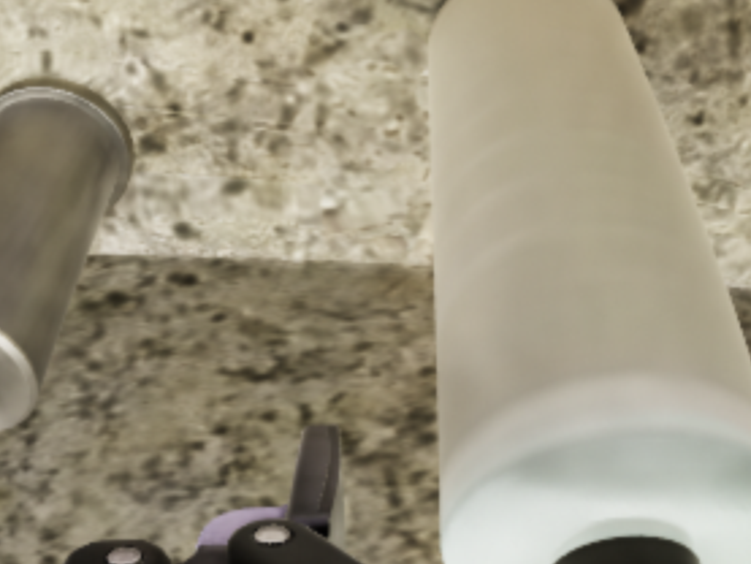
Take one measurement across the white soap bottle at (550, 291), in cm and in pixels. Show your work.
Real size ≈ 5.7 cm
Opposite edges: (434, 295), (726, 287)
Size in the image = √((726 - 434)² + (295 - 287)²) = 292 px
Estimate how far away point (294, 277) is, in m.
0.325
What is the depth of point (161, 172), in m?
0.301
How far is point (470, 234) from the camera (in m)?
0.177
